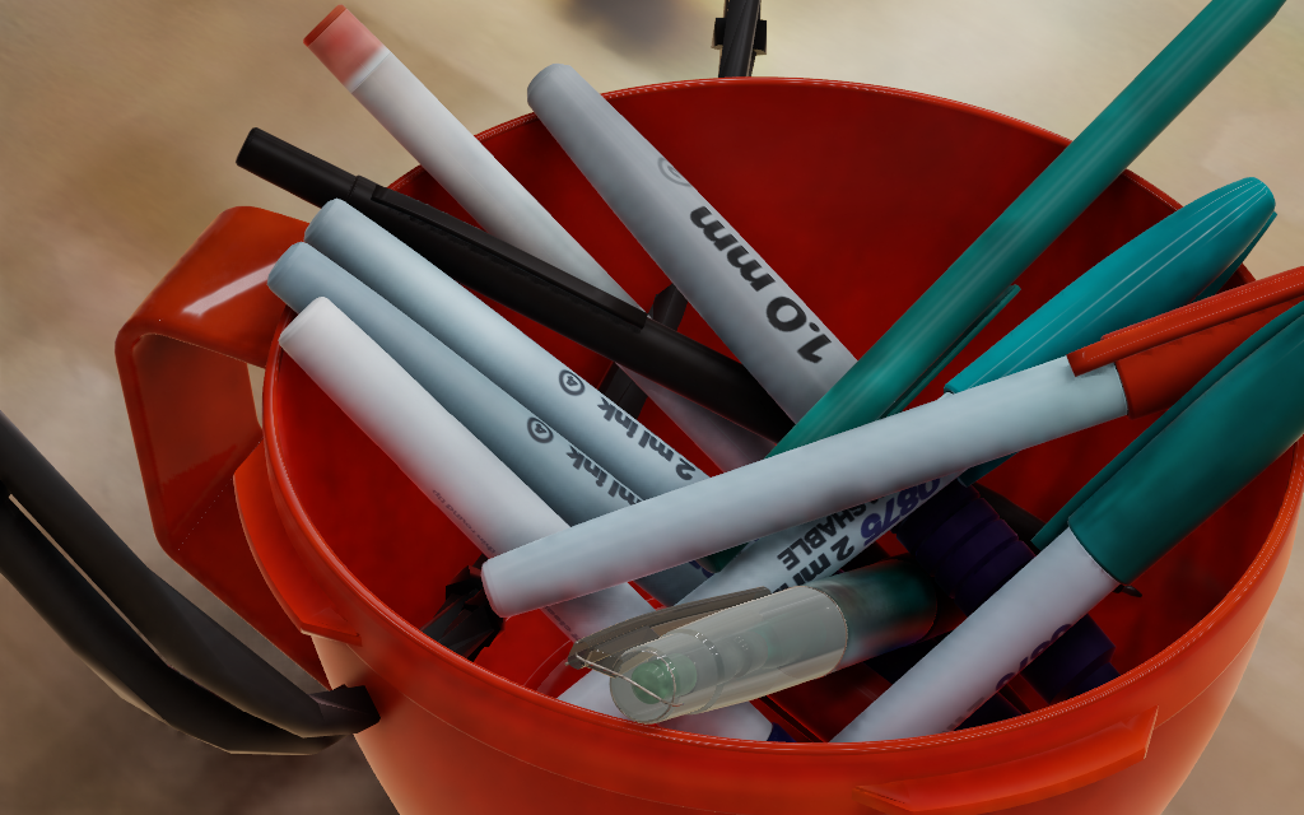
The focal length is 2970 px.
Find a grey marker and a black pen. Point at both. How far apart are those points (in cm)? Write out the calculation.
Grey marker: pixel (741, 307), depth ≈ 41.5 cm
Black pen: pixel (743, 392), depth ≈ 42.1 cm
Offset in the image plane ≈ 1.2 cm
Depth offset = 42.1 − 41.5 = 0.6 cm
Total distance = √(offset in the image plane² + depth offset²) = √(1.2² + 0.6²) = 1.3 cm
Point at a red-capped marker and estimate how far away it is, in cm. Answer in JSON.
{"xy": [1020, 422], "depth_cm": 38.5}
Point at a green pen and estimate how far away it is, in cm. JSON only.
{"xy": [917, 333], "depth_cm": 40.6}
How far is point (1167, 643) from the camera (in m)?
0.43
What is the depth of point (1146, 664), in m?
0.35
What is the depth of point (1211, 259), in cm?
40.1
